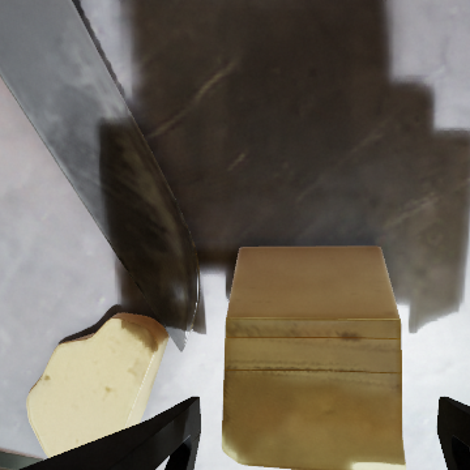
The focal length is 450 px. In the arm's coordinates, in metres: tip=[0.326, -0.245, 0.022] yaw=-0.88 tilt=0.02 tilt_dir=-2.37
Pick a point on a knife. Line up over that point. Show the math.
Knife: pixel (93, 145)
Where the gripper would land: (315, 359)
Offset right in the picture ≈ -0.085 m
Offset up in the picture ≈ 0.092 m
Picture right, in the arm's axes = (cos(yaw), sin(yaw)) = (cos(-0.88), sin(-0.88)) = (0.637, -0.771)
Picture up, in the arm's axes = (-sin(yaw), cos(yaw)) = (0.771, 0.637)
Move = offset right × picture right + offset up × picture up = -0.085 × (0.637, -0.771) + 0.092 × (0.771, 0.637) = (0.017, 0.124) m
Goal = tip + move = (0.326, -0.245) + (0.017, 0.124) = (0.343, -0.121) m
Length of the move = √(0.017² + 0.124²) = 0.125 m
Lined up before moving (within 0.02 m)? 0.125 ≥ 0.02, so no
